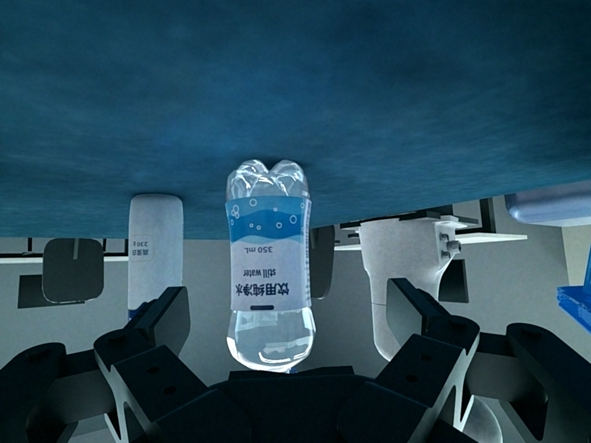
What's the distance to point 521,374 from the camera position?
3.7 in
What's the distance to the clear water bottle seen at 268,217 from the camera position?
8.6 in
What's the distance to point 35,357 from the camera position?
3.5 in
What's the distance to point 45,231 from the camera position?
23.0 in
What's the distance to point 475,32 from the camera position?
4.3 in
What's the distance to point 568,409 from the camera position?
2.9 in
